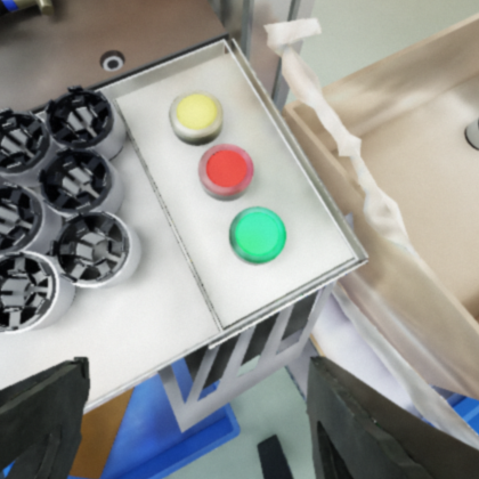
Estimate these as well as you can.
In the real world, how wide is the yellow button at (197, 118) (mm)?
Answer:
22 mm
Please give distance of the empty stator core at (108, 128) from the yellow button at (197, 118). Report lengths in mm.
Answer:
47 mm
